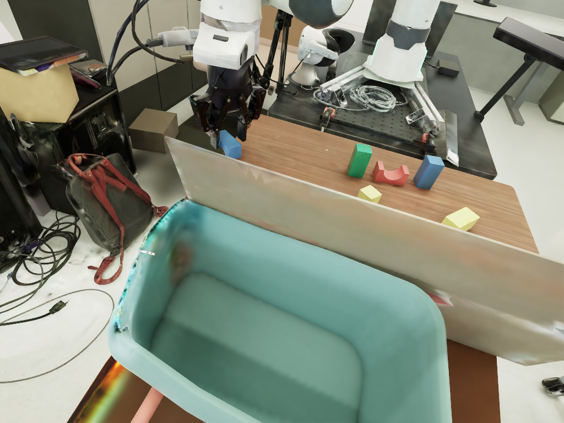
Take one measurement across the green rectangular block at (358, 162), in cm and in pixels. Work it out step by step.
Physical size ≈ 6.4 cm
Edges: (354, 176), (365, 144)
Apparent size = √((365 − 354)² + (176 − 144)²) = 34 px
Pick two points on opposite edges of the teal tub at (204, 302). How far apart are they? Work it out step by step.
Physical size ≈ 39.5 cm
Edges: (113, 310), (440, 310)
Apparent size = 440 − 113 = 327 px
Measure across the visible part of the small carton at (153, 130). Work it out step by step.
Physical size ≈ 28.4 cm
Edges: (129, 126), (177, 134)
Apparent size = √((177 − 129)² + (134 − 126)²) = 49 px
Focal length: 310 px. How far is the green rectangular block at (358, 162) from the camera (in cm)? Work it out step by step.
Distance = focal length × physical size / apparent size = 310 × 6.4 / 34 = 58.4 cm
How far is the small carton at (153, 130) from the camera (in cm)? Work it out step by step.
Distance = focal length × physical size / apparent size = 310 × 28.4 / 49 = 179.7 cm
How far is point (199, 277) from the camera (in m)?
0.564
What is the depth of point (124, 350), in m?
0.345
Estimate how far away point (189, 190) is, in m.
0.442
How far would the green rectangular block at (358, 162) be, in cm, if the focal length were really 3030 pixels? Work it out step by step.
Distance = focal length × physical size / apparent size = 3030 × 6.4 / 34 = 570.4 cm
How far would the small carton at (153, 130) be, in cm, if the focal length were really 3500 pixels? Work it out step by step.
Distance = focal length × physical size / apparent size = 3500 × 28.4 / 49 = 2028.6 cm
